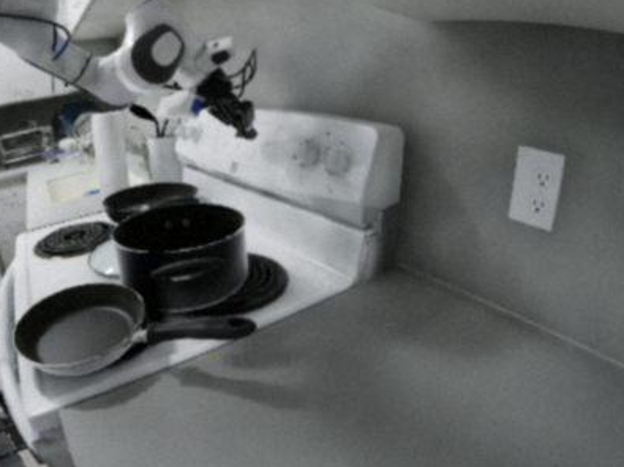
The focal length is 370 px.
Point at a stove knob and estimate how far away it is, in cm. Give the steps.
Position in the image: (332, 163)
Edges: (332, 176), (341, 145)
Size in pixels = √((341 - 332)² + (176 - 145)²) = 32 px
Physical size ≈ 5.5 cm
Depth = focal length × physical size / size in pixels = 370 × 5.5 / 32 = 63.6 cm
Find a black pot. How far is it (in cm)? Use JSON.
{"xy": [209, 265], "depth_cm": 46.7}
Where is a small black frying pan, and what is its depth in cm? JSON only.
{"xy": [60, 332], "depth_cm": 47.9}
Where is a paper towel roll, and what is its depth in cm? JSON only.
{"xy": [106, 150], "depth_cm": 106.4}
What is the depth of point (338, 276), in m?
0.655
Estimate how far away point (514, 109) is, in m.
0.447
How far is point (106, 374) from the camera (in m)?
0.428
